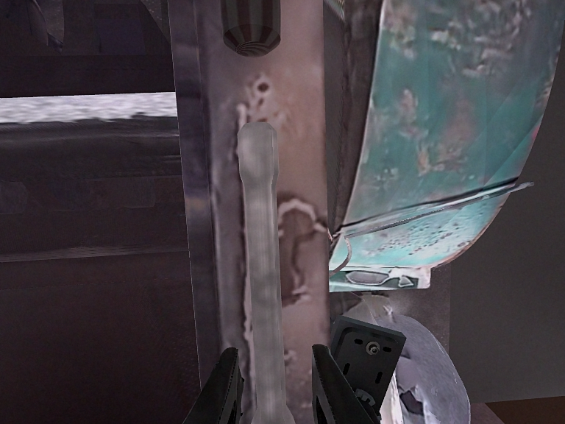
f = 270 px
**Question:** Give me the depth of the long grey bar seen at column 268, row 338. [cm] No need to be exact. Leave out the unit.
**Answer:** 10

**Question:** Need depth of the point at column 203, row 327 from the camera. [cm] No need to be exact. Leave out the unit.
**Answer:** 11

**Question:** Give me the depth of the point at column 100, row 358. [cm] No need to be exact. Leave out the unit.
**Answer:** 21

